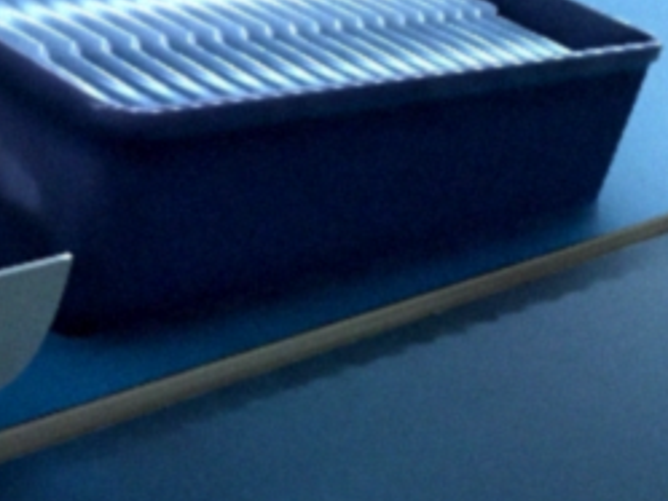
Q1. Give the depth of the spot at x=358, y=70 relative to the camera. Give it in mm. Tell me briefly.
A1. Measured from the camera, the spot at x=358, y=70 is 501 mm away.

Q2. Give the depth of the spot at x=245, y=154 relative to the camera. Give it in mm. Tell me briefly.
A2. Measured from the camera, the spot at x=245, y=154 is 414 mm away.

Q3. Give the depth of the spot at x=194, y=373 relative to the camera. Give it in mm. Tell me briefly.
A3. Measured from the camera, the spot at x=194, y=373 is 407 mm away.

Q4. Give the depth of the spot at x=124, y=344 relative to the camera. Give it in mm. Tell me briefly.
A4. Measured from the camera, the spot at x=124, y=344 is 406 mm away.

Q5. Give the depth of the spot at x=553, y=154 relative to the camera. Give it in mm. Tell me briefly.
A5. Measured from the camera, the spot at x=553, y=154 is 546 mm away.

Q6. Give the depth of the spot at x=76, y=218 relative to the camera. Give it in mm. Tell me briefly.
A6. Measured from the camera, the spot at x=76, y=218 is 386 mm away.

